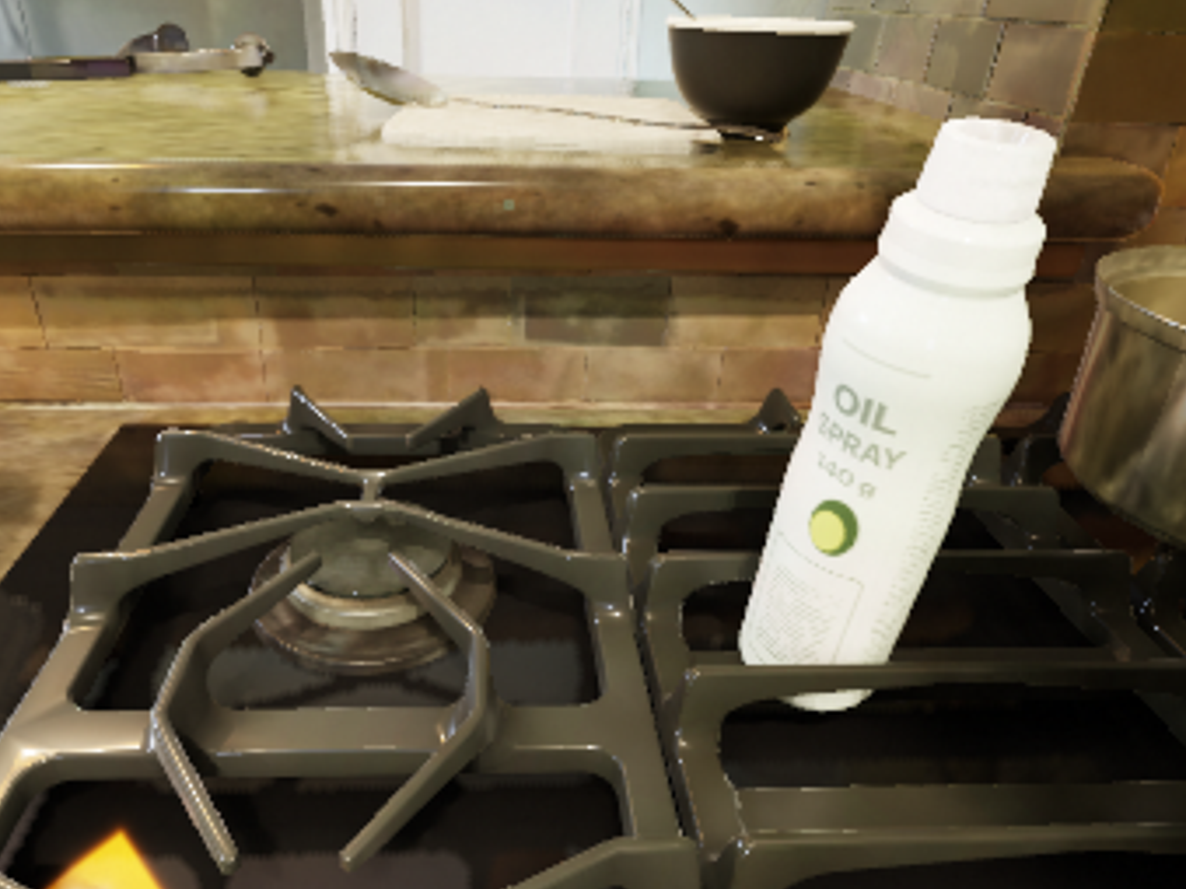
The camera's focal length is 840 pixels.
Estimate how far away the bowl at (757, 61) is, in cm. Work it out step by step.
Physical size ~ 9.7 cm
Opposite edges: (672, 75), (835, 75)
Size in pixels = 835 - 672 = 163 px
Depth = focal length * physical size / size in pixels = 840 * 9.7 / 163 = 50.0 cm
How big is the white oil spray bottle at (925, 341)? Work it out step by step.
Physical size ~ 17.3 cm
Opposite edges: (835, 664), (988, 119)
Size in pixels = sqrt((988 - 835)**2 + (664 - 119)**2) = 566 px
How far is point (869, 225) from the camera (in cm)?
46.5
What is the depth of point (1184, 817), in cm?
27.4
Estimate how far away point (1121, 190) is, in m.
0.47
